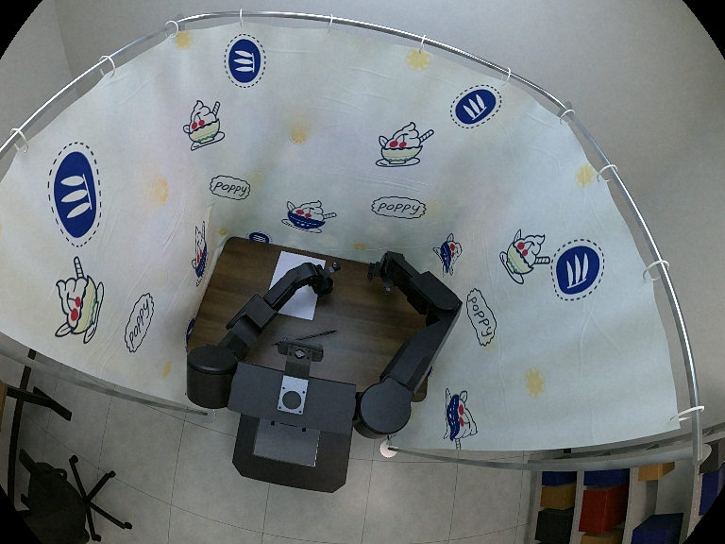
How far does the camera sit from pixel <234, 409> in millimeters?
~507 millimeters
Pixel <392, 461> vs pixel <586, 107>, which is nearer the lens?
pixel <586, 107>
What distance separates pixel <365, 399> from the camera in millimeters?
~580 millimeters
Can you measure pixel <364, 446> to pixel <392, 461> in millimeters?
~206 millimeters
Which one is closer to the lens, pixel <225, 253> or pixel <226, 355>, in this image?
pixel <226, 355>
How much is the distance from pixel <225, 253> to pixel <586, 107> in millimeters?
~2095 millimeters
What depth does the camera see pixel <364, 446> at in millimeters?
~1570 millimeters
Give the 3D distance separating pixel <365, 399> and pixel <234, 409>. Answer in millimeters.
~278 millimeters
